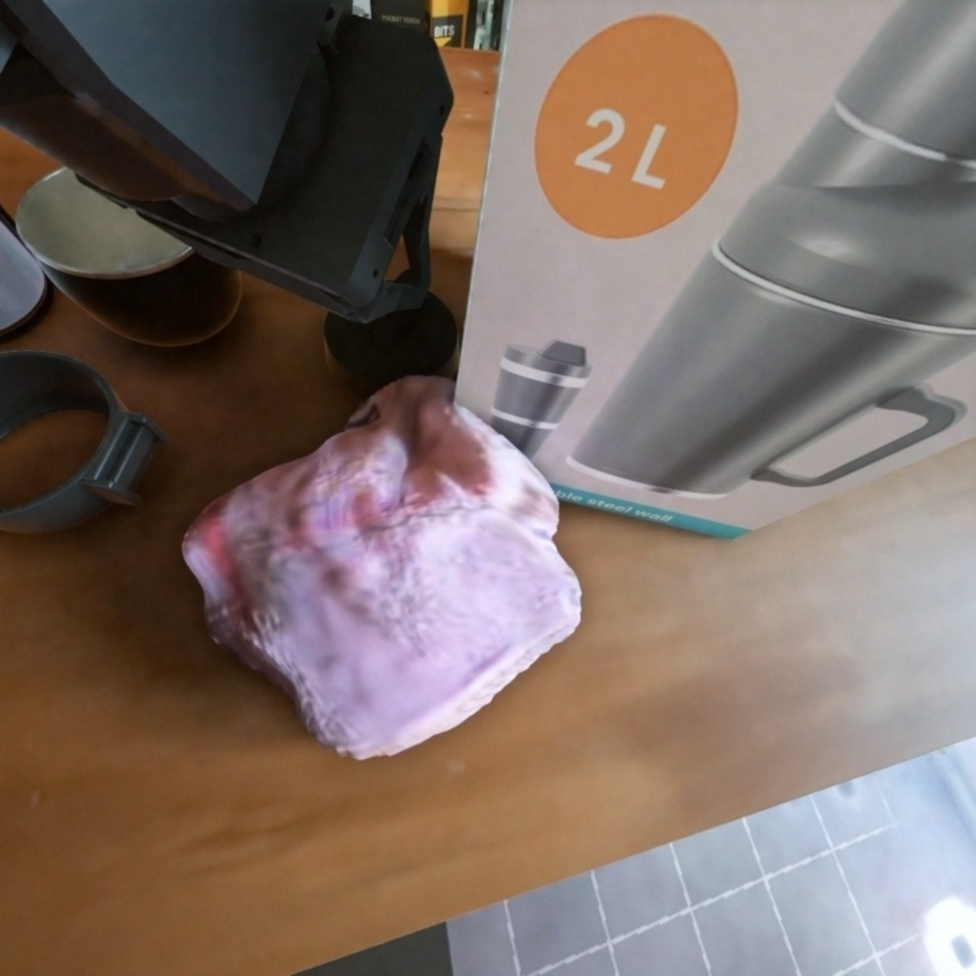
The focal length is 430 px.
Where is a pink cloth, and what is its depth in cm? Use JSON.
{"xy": [400, 640], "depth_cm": 14.6}
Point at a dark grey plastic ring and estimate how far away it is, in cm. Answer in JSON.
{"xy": [134, 437], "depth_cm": 18.1}
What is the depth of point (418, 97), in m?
0.107
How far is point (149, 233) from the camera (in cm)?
22.7
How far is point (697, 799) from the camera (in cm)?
18.4
